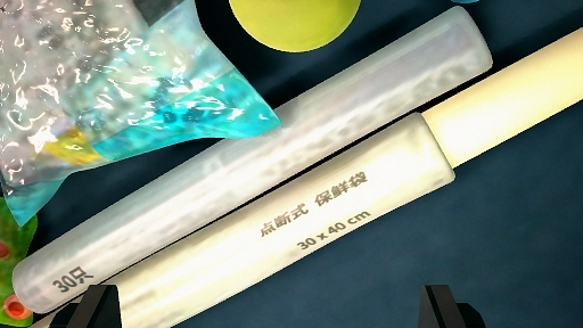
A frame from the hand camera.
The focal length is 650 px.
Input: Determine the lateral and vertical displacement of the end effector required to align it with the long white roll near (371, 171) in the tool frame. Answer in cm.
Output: The in-plane displacement from the gripper axis to the long white roll near (371, 171) amounts to 5.0 cm to the right and 2.6 cm down.
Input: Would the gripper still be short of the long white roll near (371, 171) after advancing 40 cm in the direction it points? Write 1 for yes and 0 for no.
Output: 0
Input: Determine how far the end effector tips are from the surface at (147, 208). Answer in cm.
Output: The surface at (147, 208) is located 19.3 cm from the end effector's fingertips.
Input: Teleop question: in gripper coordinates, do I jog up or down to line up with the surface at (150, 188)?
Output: For pointing at the surface at (150, 188), the required vertical shift in the gripper frame is down.
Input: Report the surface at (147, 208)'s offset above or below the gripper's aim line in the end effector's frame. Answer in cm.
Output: In the end effector's frame, the vertical correction needed to align with the surface at (147, 208) is 4.9 cm down.
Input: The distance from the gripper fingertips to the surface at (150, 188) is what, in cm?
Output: Right now, the surface at (150, 188) is 19.8 cm from the gripper tips.
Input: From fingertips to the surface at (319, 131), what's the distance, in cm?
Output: The distance separating the surface at (319, 131) from the fingertips is 16.8 cm.
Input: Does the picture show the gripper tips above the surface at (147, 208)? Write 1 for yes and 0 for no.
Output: 0.
